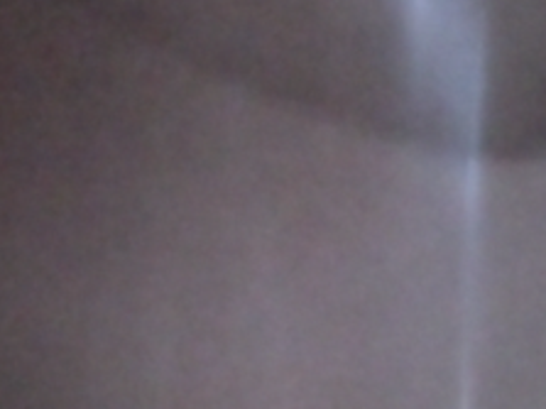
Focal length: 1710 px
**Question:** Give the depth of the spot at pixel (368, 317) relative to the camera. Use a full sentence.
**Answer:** From the viewpoint of this photo, the spot at pixel (368, 317) is 3.1 inches away.

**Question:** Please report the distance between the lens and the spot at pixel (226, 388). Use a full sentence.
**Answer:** In this image, the depth of the spot at pixel (226, 388) is roughly 3.1 inches.

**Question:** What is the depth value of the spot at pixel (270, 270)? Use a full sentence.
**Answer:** Looking through the camera, the spot at pixel (270, 270) is about 3.0 inches away.

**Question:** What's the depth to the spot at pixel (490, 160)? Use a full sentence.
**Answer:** Measured from the camera, the spot at pixel (490, 160) is 3.1 inches away.

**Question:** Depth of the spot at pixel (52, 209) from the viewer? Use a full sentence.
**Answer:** The spot at pixel (52, 209) is at a depth of 2.9 inches.

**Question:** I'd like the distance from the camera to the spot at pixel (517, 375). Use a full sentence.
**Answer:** From the lens, the spot at pixel (517, 375) is about 3.6 inches away.

